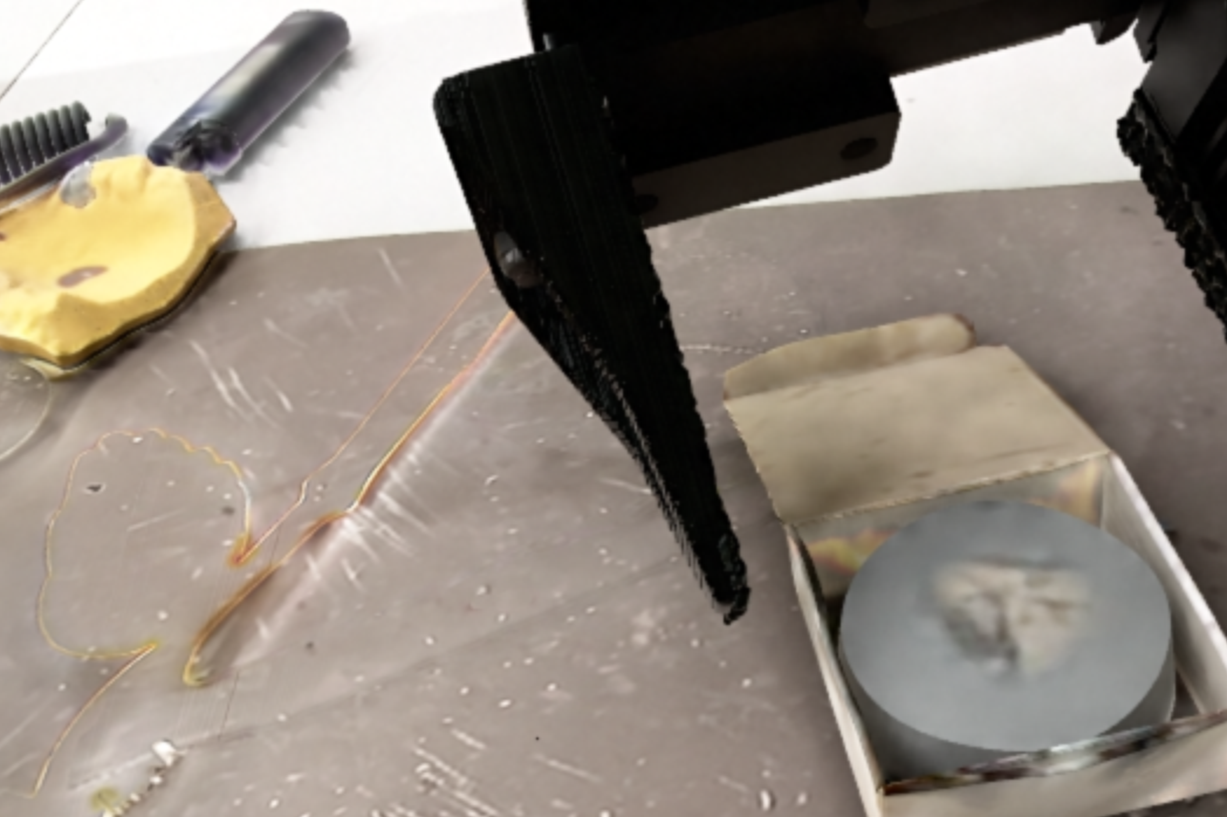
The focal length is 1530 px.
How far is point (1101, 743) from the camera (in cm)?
19.9
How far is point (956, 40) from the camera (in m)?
0.242
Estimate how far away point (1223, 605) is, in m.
0.237
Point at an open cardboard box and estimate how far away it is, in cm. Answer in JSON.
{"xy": [839, 441], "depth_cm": 25.9}
